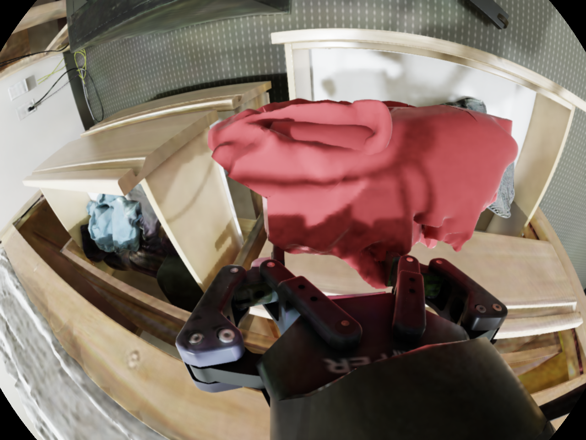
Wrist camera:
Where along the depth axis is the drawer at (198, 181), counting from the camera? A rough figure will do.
13 in
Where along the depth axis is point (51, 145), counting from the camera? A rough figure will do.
31 in
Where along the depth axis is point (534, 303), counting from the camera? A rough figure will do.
8 in
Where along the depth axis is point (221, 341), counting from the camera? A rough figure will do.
3 in
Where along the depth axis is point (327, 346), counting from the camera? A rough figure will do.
3 in
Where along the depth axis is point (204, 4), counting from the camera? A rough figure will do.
13 in
